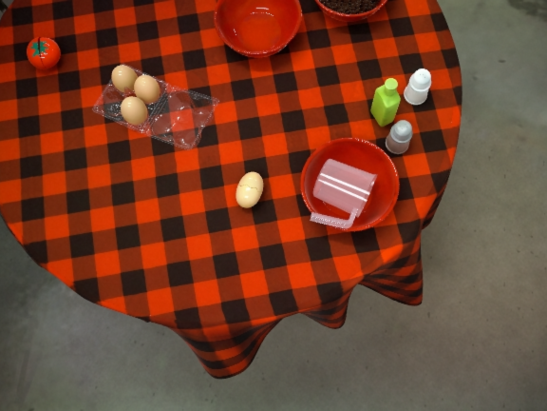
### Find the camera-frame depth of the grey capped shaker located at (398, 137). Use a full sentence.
The camera is separated from the grey capped shaker located at (398, 137) by 95.3 centimeters.

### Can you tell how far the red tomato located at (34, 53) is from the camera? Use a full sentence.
The distance between the lens and the red tomato located at (34, 53) is 105.5 centimeters.

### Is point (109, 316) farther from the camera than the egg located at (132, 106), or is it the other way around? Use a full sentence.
Seen from the camera, of point (109, 316) and the egg located at (132, 106) the further one is point (109, 316).

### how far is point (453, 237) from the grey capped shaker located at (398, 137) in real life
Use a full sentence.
A straight line from the grey capped shaker located at (398, 137) to point (453, 237) would be 85.4 centimeters long.

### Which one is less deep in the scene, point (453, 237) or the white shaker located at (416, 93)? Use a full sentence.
Between the white shaker located at (416, 93) and point (453, 237), the nearer to the camera turns out to be the white shaker located at (416, 93).

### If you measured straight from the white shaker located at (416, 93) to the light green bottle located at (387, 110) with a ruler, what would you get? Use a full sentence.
The estimated distance from the light green bottle located at (387, 110) to the white shaker located at (416, 93) is 7.9 centimeters.

